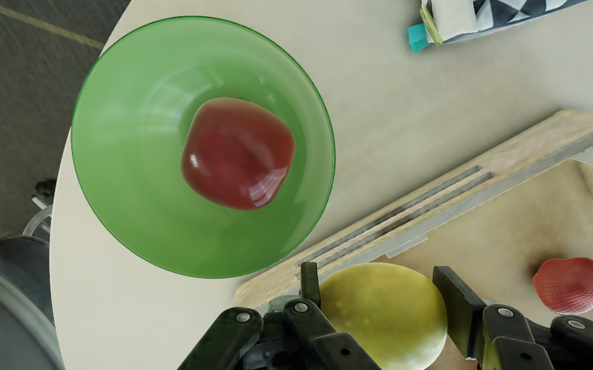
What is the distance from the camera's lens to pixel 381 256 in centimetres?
30.5

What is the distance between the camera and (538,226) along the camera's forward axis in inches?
11.47

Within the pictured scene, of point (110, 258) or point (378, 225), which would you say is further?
point (110, 258)

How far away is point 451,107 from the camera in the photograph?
27.4 cm

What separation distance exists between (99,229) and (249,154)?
0.598 feet

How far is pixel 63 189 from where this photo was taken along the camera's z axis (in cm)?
30.7

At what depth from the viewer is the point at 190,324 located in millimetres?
339

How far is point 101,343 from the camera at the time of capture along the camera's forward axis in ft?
1.147

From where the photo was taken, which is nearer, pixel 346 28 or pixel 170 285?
pixel 346 28

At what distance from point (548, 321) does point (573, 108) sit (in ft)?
0.602

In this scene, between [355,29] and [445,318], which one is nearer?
[445,318]

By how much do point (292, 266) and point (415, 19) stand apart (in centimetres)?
21.0

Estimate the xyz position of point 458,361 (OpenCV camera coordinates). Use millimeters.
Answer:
(149, 162, 330)

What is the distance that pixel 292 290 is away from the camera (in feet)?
0.855

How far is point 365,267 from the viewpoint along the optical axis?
0.150 meters

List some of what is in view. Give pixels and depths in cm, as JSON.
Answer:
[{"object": "red fruit", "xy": [225, 169], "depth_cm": 22.2}]

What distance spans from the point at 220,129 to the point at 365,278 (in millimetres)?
129

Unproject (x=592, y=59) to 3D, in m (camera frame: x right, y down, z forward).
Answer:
(0.215, -0.091, 0.260)
